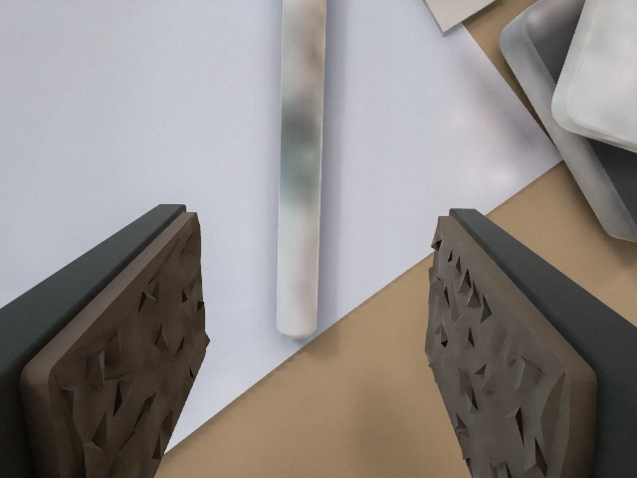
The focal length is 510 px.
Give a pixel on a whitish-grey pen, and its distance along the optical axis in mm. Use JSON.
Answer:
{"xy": [298, 132], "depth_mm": 120}

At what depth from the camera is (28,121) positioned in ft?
0.43

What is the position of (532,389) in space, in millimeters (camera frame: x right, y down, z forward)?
(18, 13, 42)

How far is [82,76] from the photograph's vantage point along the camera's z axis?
13.0 cm

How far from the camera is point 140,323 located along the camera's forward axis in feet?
0.18

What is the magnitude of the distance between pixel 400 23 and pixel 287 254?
64 mm

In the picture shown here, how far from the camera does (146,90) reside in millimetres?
130

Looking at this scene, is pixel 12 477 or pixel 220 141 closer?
pixel 12 477

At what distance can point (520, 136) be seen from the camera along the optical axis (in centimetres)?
13.1

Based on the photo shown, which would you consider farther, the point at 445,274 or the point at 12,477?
the point at 445,274

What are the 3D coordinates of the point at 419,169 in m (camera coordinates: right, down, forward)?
(0.026, -0.018, 0.132)

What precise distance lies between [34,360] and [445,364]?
0.168 feet

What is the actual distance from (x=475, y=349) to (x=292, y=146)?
0.07 meters

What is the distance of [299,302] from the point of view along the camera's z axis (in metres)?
0.12

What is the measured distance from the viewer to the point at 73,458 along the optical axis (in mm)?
40

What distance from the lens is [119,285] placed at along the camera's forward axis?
0.05 metres
